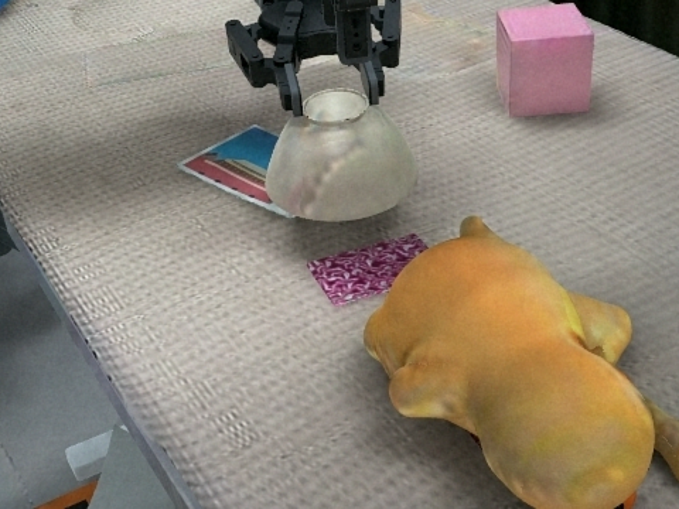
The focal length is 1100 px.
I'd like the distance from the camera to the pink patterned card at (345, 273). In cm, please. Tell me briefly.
78.2 cm.
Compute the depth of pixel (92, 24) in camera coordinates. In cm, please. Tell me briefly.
That's 121.7 cm.
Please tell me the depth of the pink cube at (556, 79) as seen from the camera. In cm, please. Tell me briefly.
94.1 cm.
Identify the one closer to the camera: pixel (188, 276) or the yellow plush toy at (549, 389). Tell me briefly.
Going with the yellow plush toy at (549, 389).
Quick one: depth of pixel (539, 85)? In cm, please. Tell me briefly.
That's 94.4 cm.
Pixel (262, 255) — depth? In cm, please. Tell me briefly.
That's 81.3 cm.
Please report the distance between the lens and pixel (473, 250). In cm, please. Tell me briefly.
It's about 62.5 cm away.
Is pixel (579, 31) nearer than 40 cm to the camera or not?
No.
